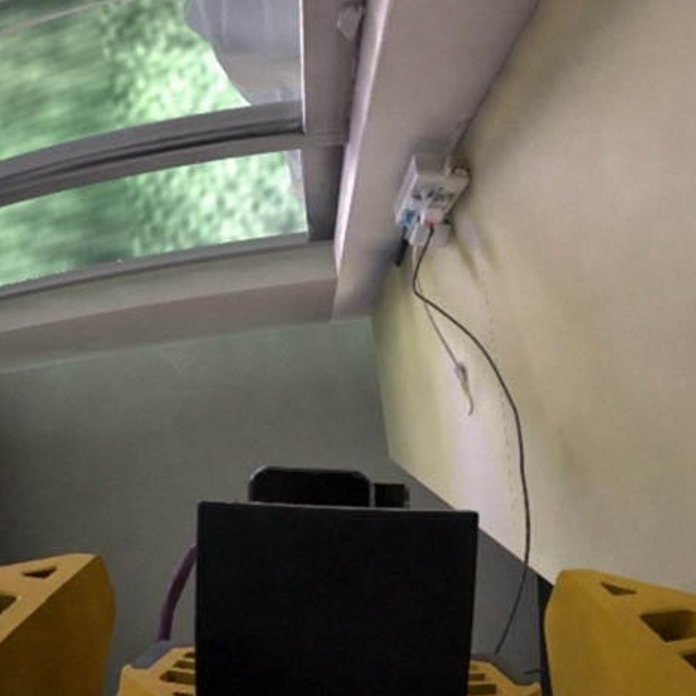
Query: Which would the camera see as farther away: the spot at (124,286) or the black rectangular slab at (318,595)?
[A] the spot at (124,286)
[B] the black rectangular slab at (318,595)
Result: A
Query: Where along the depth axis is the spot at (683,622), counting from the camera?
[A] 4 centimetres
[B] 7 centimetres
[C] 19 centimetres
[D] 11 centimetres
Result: B
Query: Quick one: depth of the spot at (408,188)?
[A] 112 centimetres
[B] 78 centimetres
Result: B
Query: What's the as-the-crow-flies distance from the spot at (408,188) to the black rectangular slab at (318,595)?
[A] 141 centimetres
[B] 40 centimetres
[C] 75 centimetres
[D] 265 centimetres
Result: C
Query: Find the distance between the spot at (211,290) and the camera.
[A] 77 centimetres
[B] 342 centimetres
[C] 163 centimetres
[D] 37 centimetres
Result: C
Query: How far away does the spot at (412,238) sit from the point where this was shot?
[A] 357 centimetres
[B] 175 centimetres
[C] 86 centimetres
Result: C
